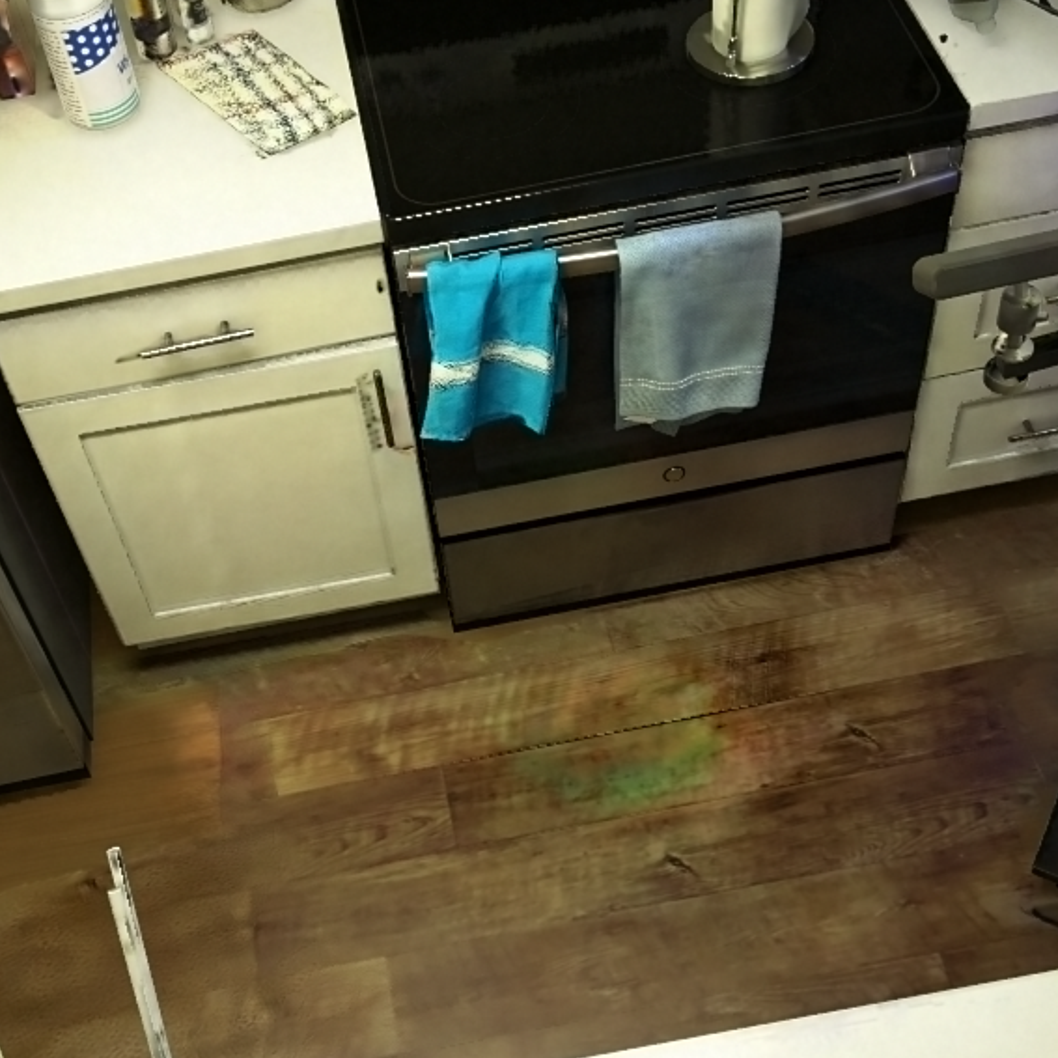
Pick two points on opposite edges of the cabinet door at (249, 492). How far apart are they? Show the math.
Real size ≈ 52.9 cm
Edges: (69, 524), (417, 463)
Size in the image = √((417 - 69)² + (524 - 463)²) = 353 px
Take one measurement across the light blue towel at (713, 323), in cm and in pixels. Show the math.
Real size ≈ 21.1 cm
Edges: (613, 323), (772, 323)
Size in the image = 772 - 613 = 159 px
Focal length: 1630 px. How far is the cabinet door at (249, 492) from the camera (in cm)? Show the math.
Distance from the camera = focal length · real size / size in the image = 1630 · 52.9 / 353 = 244.3 cm
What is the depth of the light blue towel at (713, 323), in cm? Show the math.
Distance from the camera = focal length · real size / size in the image = 1630 · 21.1 / 159 = 216.3 cm
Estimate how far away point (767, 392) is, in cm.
240.9
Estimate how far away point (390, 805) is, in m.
2.58
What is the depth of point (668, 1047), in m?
1.35
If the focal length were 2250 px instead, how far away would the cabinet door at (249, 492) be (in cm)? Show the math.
Distance from the camera = focal length · real size / size in the image = 2250 · 52.9 / 353 = 337.2 cm
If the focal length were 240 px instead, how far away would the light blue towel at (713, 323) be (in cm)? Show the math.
Distance from the camera = focal length · real size / size in the image = 240 · 21.1 / 159 = 31.8 cm
